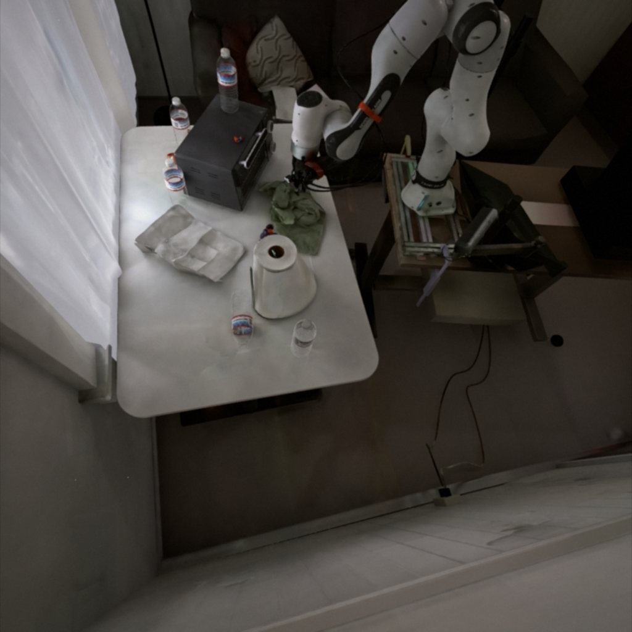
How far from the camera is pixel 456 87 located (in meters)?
1.042

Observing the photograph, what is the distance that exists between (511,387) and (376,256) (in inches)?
42.95

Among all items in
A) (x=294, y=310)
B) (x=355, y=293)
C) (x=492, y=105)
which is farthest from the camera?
(x=492, y=105)

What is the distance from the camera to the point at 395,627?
0.466m

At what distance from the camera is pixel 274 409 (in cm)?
181.7

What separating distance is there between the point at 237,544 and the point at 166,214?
134.6 cm

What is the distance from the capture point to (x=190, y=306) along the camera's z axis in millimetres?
1195

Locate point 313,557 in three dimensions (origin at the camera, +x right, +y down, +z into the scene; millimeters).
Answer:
(-8, 694, 1057)

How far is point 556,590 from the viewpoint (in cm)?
46.4

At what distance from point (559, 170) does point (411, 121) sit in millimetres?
949

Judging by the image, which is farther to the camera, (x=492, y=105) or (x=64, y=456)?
(x=492, y=105)

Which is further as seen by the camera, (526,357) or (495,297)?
(526,357)

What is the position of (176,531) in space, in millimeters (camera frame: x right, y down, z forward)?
(-582, 900, 1540)

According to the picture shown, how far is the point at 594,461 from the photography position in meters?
1.652

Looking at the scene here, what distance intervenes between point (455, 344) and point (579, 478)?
2.872 ft

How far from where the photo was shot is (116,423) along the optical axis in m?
1.253

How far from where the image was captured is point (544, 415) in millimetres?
1998

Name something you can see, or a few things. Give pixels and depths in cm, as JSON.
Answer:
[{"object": "water bottle", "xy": [178, 179], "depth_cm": 123.8}, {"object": "white paper towel sheet", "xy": [226, 250], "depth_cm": 128.6}, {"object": "black toaster oven", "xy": [234, 184], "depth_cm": 125.2}, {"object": "white paper towel roll", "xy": [286, 284], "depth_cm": 103.8}]
